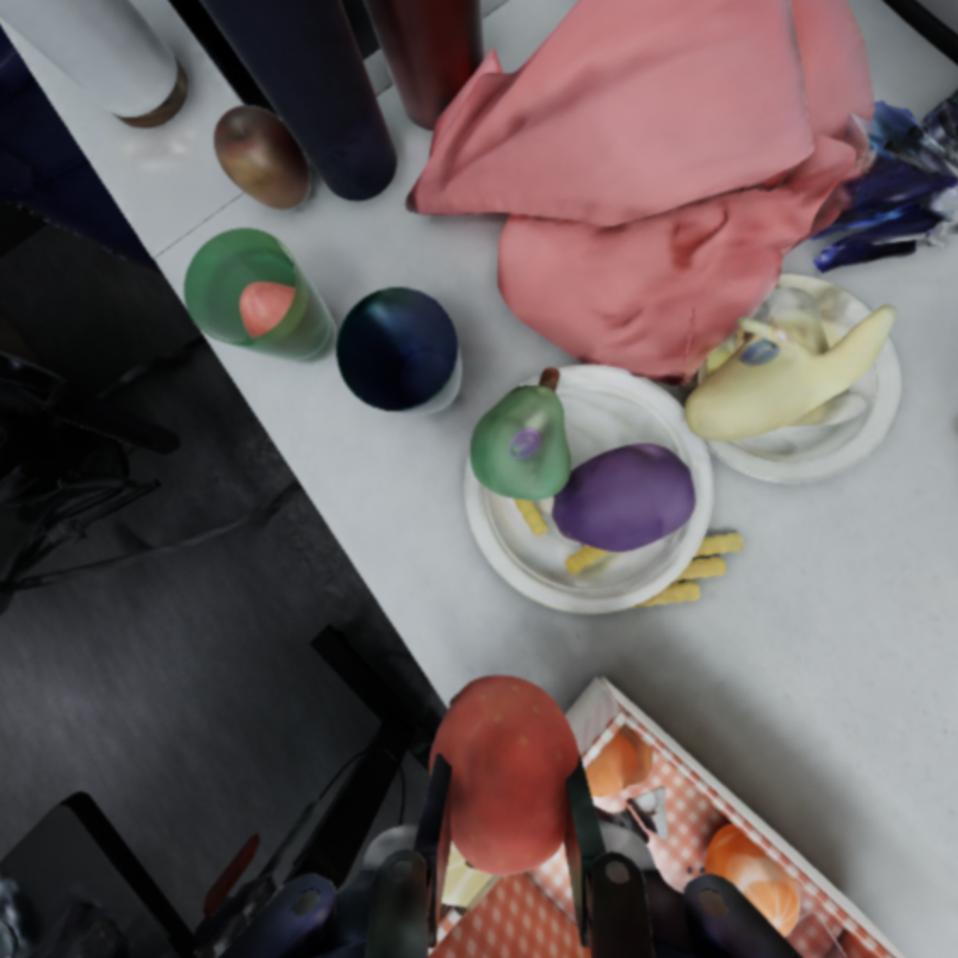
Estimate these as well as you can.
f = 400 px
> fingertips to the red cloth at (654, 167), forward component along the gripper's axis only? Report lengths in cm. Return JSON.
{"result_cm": 7.7}
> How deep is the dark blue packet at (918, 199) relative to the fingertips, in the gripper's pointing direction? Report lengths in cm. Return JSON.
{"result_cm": 12.5}
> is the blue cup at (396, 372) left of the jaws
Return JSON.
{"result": true}
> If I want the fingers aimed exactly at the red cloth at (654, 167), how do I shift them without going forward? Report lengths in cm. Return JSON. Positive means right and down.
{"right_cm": 8.6, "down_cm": -28.1}
